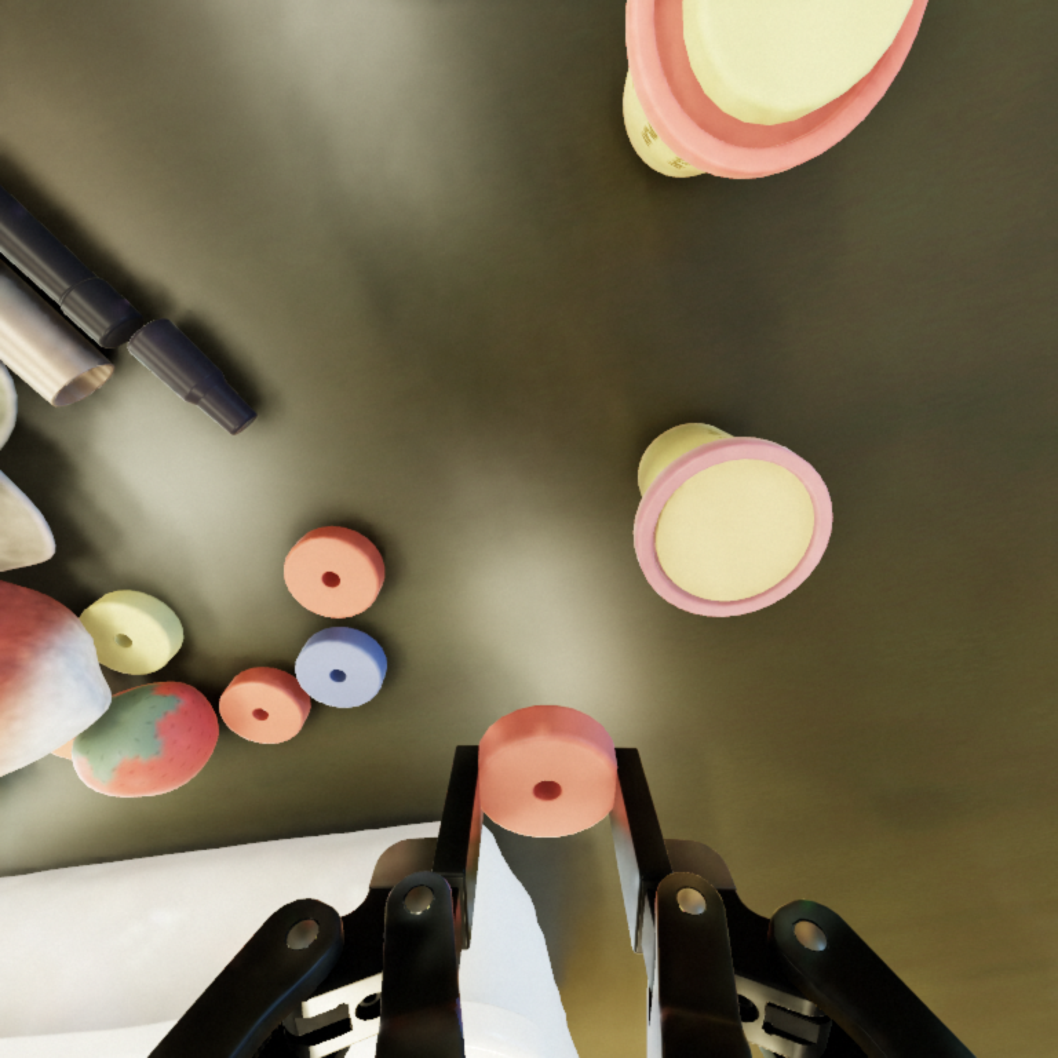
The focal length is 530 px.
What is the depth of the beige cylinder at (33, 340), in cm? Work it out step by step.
True span ≈ 2.2 cm
Edge pixels: (9, 367), (59, 314)
Span in pixels = √((59 - 9)² + (367 - 314)²) = 73 px
Depth = focal length · true span / span in pixels = 530 · 2.2 / 73 = 16.0 cm
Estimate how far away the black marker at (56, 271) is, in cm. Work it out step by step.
True span ≈ 1.4 cm
Edge pixels: (41, 288), (73, 253)
Span in pixels = √((73 - 41)² + (288 - 253)²) = 47 px
Depth = focal length · true span / span in pixels = 530 · 1.4 / 47 = 15.8 cm
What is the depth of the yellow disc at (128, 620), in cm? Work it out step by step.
True span ≈ 3.7 cm
Edge pixels: (115, 591), (153, 672)
Span in pixels = √((153 - 115)² + (672 - 591)²) = 89 px
Depth = focal length · true span / span in pixels = 530 · 3.7 / 89 = 22.0 cm
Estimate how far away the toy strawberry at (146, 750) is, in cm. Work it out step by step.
True span ≈ 4.4 cm
Edge pixels: (131, 689), (158, 794)
Span in pixels = √((158 - 131)² + (794 - 689)²) = 108 px
Depth = focal length · true span / span in pixels = 530 · 4.4 / 108 = 21.6 cm
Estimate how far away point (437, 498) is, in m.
0.202
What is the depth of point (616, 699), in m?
0.245
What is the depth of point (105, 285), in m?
0.162
